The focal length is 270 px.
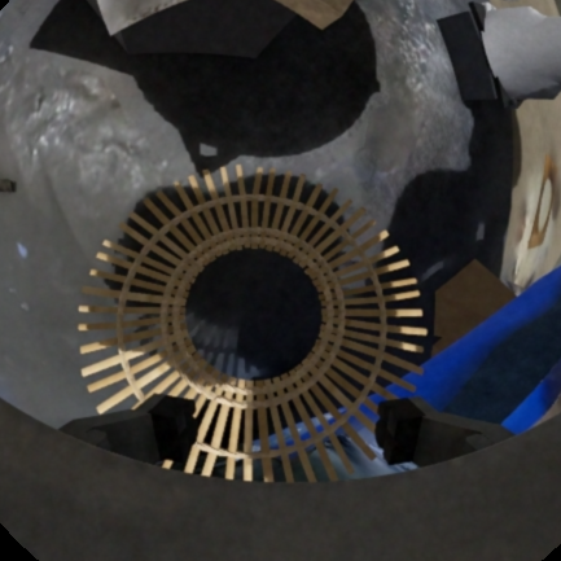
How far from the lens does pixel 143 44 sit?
0.131 m

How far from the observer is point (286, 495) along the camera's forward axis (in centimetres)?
3.0

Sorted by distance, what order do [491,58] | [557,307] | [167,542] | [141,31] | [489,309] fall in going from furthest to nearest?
[489,309]
[491,58]
[557,307]
[141,31]
[167,542]

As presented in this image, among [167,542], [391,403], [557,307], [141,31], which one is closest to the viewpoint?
[167,542]

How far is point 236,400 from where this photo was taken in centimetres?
14.4

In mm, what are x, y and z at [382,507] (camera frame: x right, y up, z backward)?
(13, -31, -25)

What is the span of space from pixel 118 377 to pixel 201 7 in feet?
0.785

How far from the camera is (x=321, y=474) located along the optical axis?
157 millimetres

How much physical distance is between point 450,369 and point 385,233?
0.140 metres

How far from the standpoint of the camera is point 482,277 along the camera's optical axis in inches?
15.91

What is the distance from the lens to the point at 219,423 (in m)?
0.141

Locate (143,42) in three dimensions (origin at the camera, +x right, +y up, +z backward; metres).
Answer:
(-0.109, 0.181, -0.127)

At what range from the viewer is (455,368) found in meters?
0.196

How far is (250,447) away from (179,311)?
95 millimetres

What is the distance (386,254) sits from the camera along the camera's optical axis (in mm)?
203

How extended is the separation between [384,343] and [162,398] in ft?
0.473

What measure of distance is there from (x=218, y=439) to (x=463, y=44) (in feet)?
1.743

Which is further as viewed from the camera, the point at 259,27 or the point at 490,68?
the point at 490,68

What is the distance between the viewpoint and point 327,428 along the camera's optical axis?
0.147 meters

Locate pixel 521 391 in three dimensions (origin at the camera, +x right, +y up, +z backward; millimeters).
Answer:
(171, -83, -123)

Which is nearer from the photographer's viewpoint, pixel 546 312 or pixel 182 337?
pixel 182 337

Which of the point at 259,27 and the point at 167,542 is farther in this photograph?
the point at 259,27

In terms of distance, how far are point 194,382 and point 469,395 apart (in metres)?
0.197
